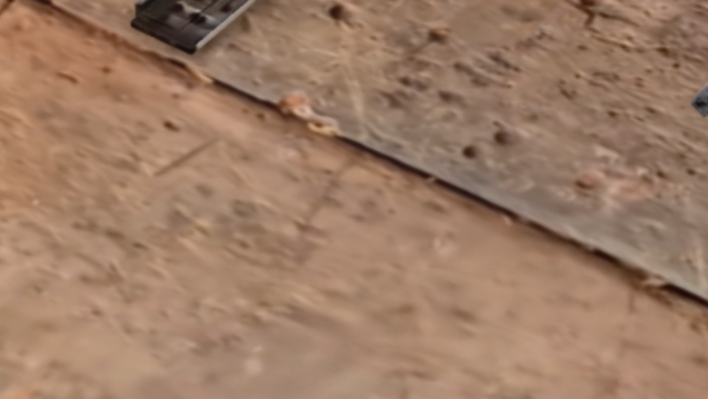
Prompt: Distance of pixel (x=140, y=14) from the lens? I need it in meters. No need to be exact. Number only.
Response: 1.4

Prompt: Checking: how far is the rectangular metal plate at pixel (x=177, y=19) from my camera right now? I need it in meters. No need to be exact. Number only.
Response: 1.4

Prompt: How far away from the viewer does pixel (x=136, y=28) sit? I need it in meters. No need to be exact. Number only.
Response: 1.4

Prompt: What depth would a depth sensor at the camera report for pixel (x=227, y=8)? I need it in meters. No need to be exact. Number only.
Response: 1.4

